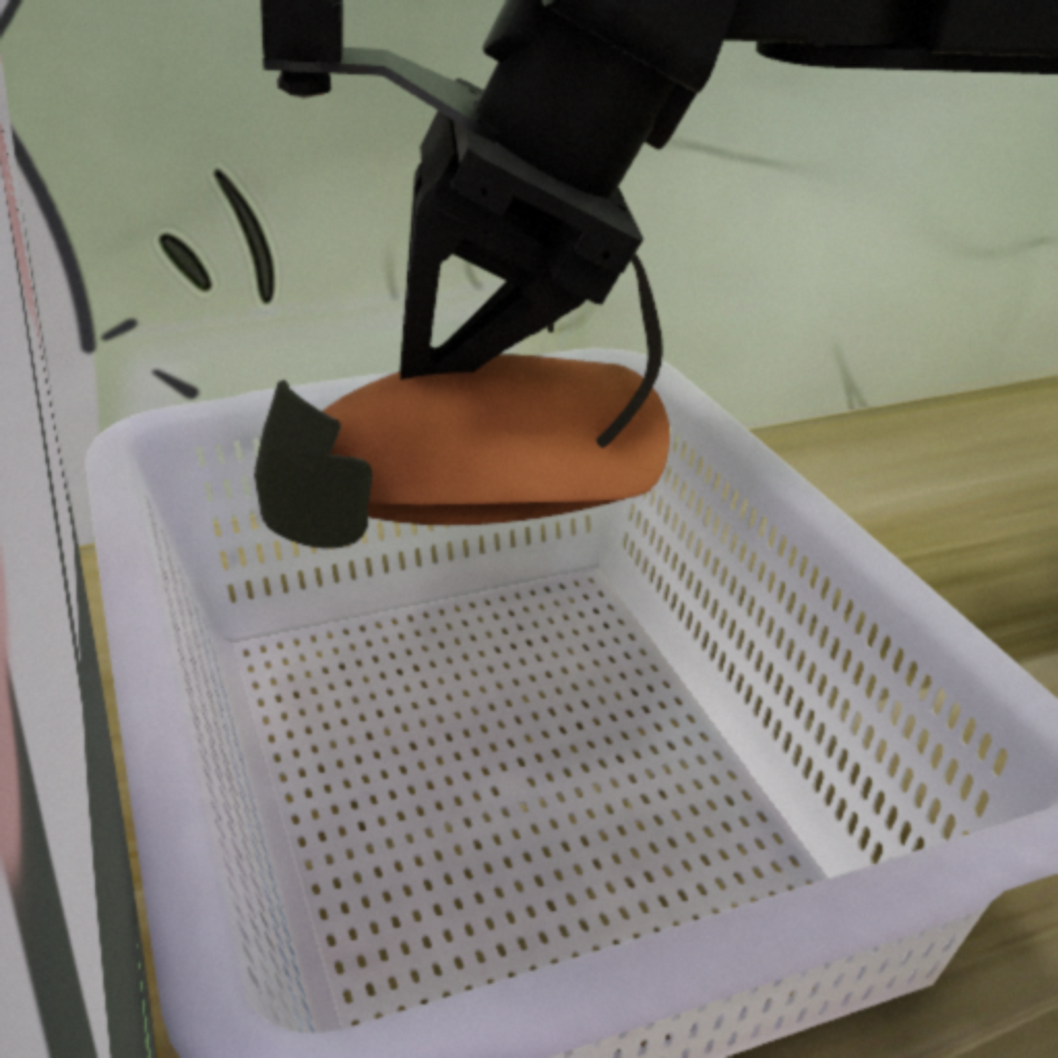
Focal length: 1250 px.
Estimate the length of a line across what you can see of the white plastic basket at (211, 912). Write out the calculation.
Physical span ≈ 27.6 cm
Edges: (124, 748), (1041, 686)
Apparent span = √((1041 − 124)² + (748 − 686)²) = 919 px
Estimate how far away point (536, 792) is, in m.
0.486
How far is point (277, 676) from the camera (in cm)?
54.3
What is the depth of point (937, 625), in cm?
41.2
